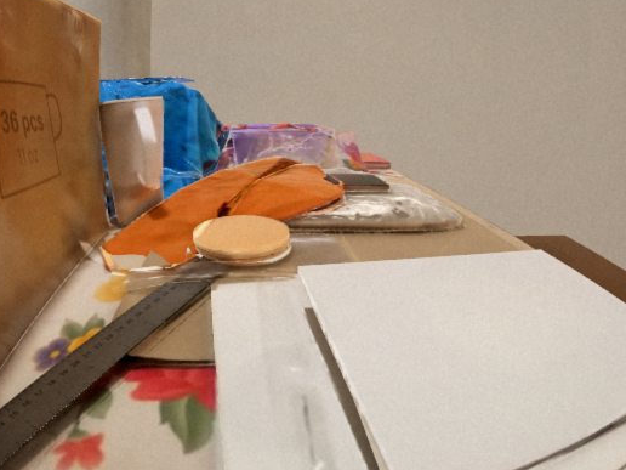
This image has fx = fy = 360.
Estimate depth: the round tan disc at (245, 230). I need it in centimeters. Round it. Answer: 34
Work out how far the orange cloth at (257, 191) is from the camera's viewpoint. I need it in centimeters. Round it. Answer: 44
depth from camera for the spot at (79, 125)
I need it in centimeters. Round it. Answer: 31
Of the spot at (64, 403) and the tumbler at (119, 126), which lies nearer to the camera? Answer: spot at (64, 403)
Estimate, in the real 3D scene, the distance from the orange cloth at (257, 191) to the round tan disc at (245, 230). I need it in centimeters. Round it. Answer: 11
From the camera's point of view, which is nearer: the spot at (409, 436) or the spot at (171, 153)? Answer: spot at (409, 436)
